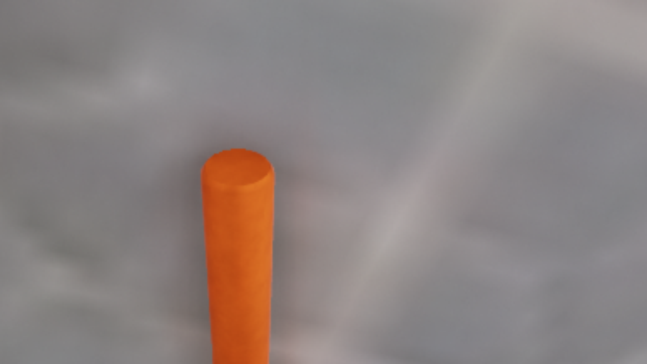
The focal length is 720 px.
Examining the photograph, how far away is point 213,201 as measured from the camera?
0.105 meters

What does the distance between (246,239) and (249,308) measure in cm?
1.5

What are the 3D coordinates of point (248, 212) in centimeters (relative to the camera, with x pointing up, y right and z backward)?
(-0.5, -1.1, -10.6)

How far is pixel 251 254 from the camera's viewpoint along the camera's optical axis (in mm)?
111

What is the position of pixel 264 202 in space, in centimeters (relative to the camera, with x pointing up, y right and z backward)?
(-0.3, -0.9, -10.7)

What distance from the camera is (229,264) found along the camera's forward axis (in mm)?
112

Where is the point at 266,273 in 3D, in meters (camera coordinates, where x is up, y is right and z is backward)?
(-0.015, -0.009, -0.116)

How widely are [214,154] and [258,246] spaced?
0.051 ft

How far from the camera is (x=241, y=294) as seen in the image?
11.5cm

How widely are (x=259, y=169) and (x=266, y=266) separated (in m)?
0.018

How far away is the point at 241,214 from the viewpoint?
106 mm

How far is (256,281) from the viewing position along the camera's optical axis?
0.377 ft

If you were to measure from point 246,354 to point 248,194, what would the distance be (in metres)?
0.035

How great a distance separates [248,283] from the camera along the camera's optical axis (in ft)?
0.375

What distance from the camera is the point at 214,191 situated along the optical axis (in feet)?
0.341

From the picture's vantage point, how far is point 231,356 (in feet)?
0.408
